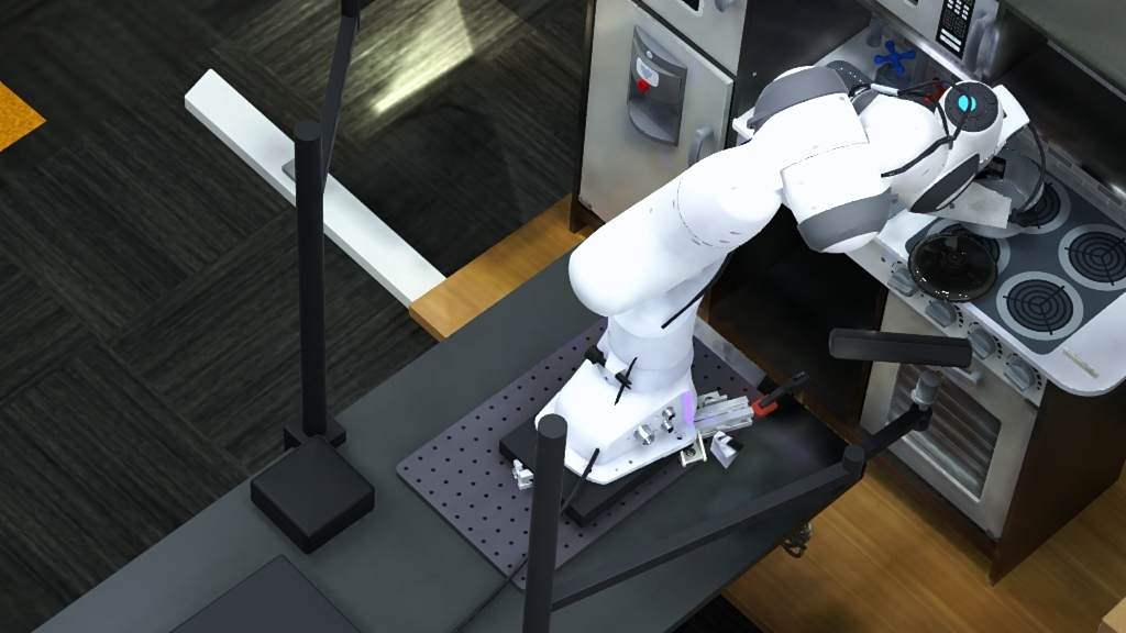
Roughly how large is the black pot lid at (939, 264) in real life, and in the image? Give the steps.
True size ≈ 12.4 cm
Edges: (908, 256), (997, 279)
Size in the image = √((997 - 908)² + (279 - 256)²) = 92 px
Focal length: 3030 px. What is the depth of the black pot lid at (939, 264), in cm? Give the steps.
Distance from the camera = focal length × true size / size in the image = 3030 × 12.4 / 92 = 408.4 cm
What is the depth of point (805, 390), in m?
4.56
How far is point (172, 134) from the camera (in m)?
5.25
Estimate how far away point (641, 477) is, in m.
3.96
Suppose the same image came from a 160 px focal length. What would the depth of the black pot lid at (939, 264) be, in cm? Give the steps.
Distance from the camera = focal length × true size / size in the image = 160 × 12.4 / 92 = 21.6 cm
